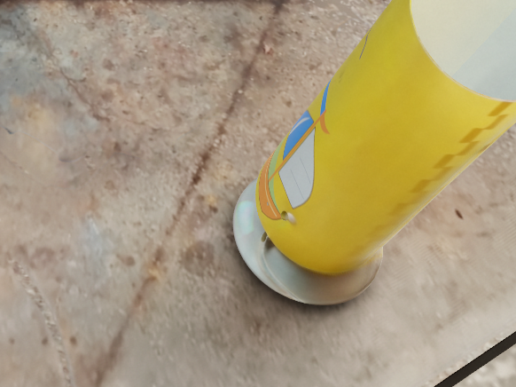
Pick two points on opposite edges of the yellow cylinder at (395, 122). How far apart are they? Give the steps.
True size ≈ 8.7 cm
Edge pixels: (338, 69), (454, 178)
Size in the image = √((454 − 338)² + (178 − 69)²) = 159 px
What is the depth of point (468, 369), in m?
0.99
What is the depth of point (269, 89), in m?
1.05
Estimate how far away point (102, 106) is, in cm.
101.1
